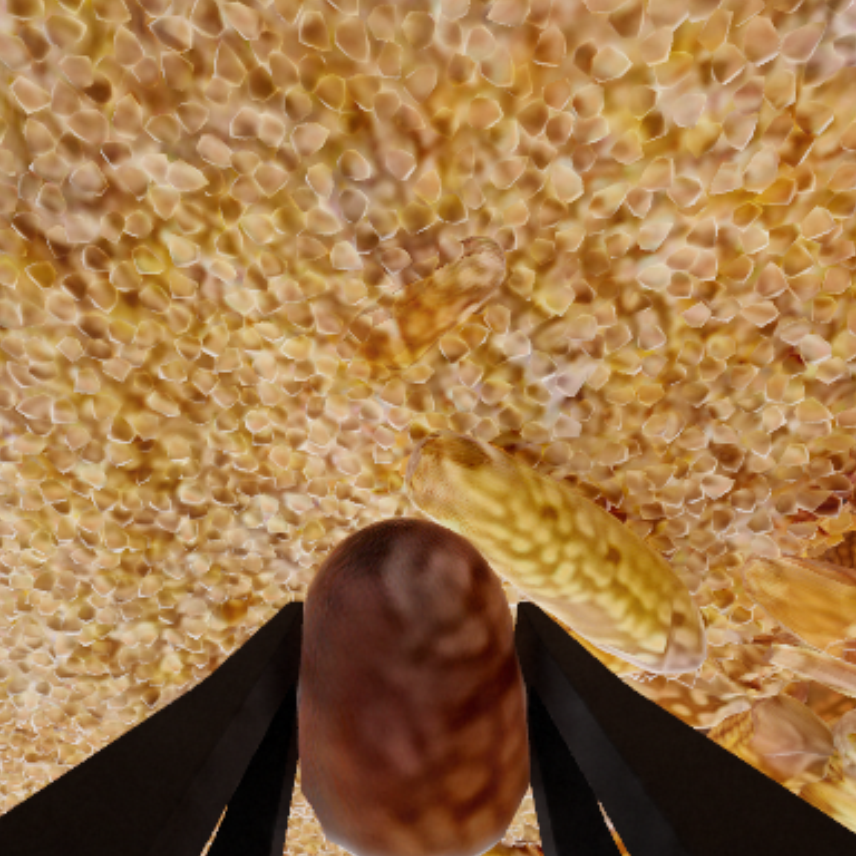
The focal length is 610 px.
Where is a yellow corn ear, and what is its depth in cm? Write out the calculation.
Location: (540, 518)
Endpoints: (417, 444), (706, 655)
Apparent size = √((706 - 417)² + (655 - 444)²) = 358 px
Physical size ≈ 10.1 cm
Distance from the camera = focal length · physical size / apparent size = 610 · 10.1 / 358 = 17.2 cm
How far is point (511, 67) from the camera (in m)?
0.136
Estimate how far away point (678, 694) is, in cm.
22.1
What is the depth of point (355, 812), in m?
0.088
